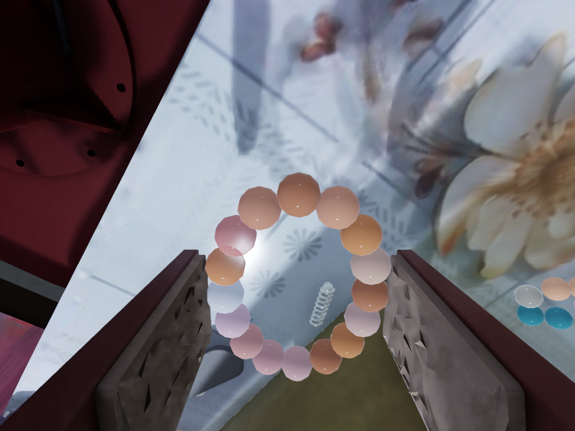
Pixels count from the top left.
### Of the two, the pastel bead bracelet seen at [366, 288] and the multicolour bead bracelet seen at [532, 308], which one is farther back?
the multicolour bead bracelet

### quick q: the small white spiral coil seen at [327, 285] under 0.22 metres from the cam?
yes

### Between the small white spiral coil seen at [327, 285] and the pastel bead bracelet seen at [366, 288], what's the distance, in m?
approx. 0.058 metres

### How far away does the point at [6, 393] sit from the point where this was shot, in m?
approx. 0.368 metres

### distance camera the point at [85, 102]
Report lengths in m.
approx. 0.312 metres

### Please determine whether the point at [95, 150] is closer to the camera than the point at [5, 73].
no

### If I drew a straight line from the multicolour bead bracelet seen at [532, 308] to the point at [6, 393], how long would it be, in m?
approx. 0.548 metres

